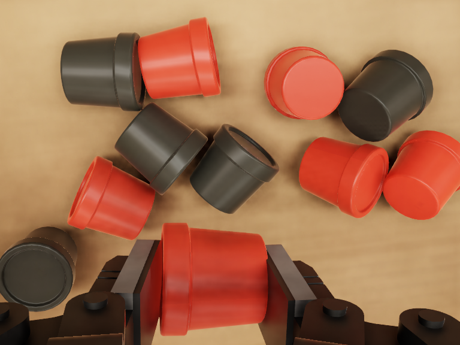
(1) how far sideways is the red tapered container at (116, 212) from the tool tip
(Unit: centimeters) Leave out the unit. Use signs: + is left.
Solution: 3.9
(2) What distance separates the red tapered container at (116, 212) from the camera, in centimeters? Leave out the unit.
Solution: 20.9
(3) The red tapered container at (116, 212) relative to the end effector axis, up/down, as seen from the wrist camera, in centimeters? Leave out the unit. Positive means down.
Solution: -0.1
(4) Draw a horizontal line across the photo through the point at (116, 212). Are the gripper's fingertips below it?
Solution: yes
